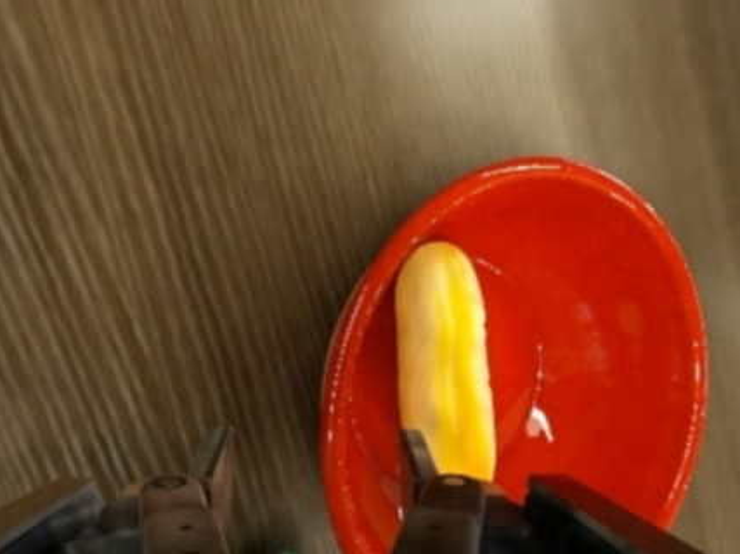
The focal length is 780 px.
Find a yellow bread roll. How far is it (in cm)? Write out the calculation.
Pixel: (442, 376)
Opposite edges: (398, 365), (486, 360)
Apparent size = sqrt((486 - 398)^2 + (365 - 360)^2) = 88 px
Actual size: about 3.0 cm
Depth = focal length * actual size / apparent size = 780 * 3.0 / 88 = 26.6 cm
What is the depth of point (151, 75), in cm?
24.3
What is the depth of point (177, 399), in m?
0.250
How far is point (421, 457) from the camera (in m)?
0.174
